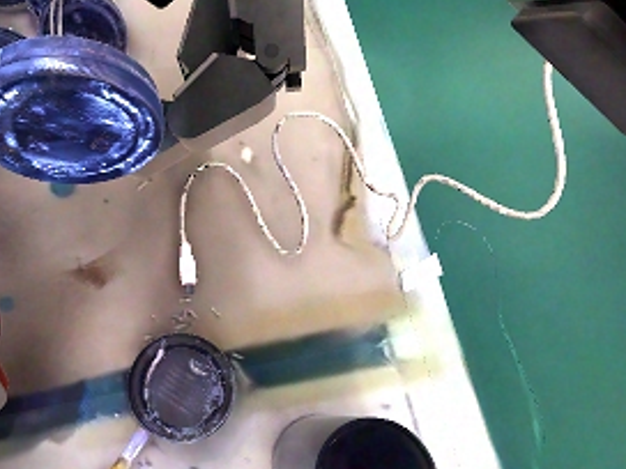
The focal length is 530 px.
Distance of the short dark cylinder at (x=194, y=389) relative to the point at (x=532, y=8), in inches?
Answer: Approx. 10.4 inches
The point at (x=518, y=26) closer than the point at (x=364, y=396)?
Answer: Yes
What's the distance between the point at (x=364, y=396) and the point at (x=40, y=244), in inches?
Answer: Approx. 9.4 inches
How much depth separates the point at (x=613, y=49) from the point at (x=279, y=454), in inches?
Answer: Approx. 9.9 inches
